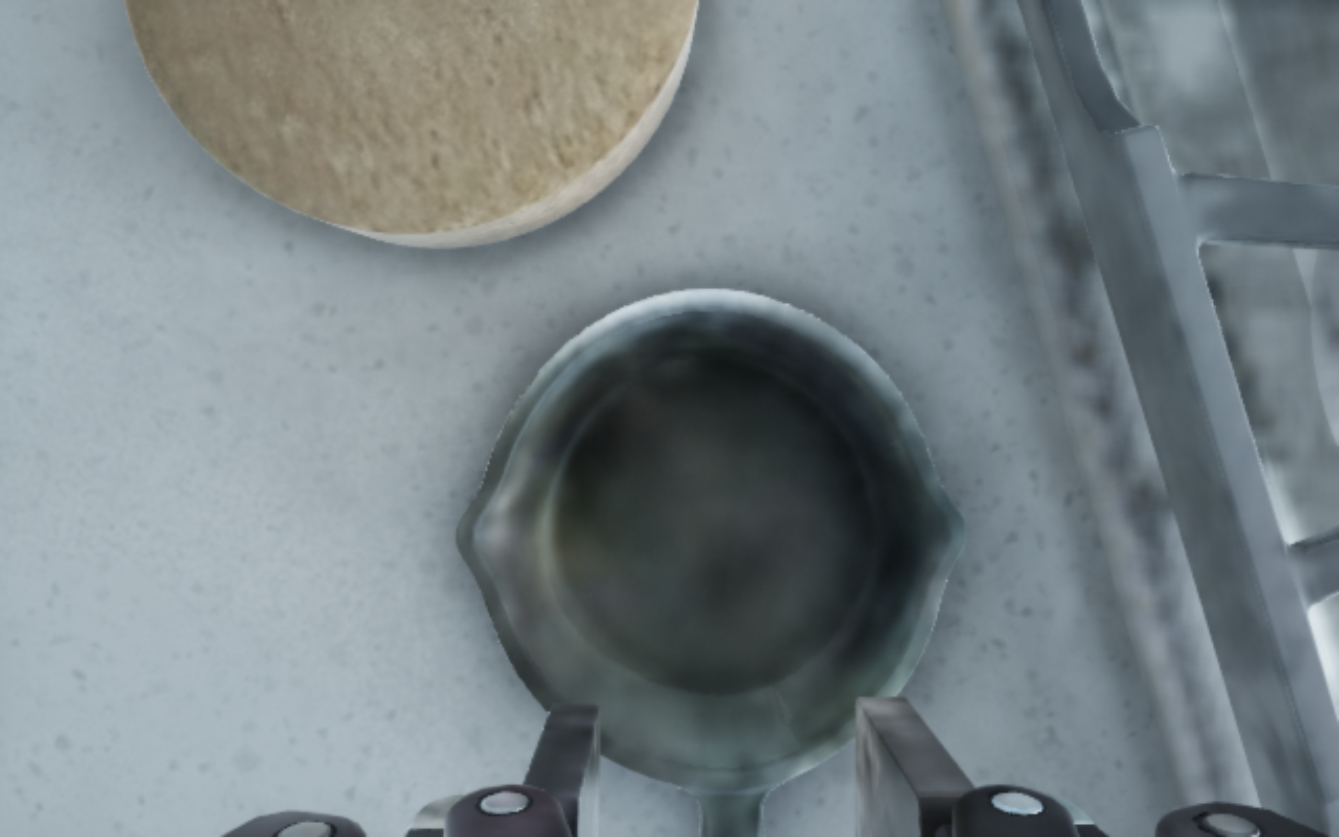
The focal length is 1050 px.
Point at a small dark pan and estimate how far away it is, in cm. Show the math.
Location: (743, 624)
Edges: (528, 385), (899, 690)
Span in the image = √((899 − 528)² + (690 − 385)²) = 480 px
True span ≈ 9.5 cm
Distance = focal length × true span / span in the image = 1050 × 9.5 / 480 = 20.8 cm
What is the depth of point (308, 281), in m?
0.23
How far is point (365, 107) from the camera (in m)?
0.20
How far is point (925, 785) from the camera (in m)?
0.12
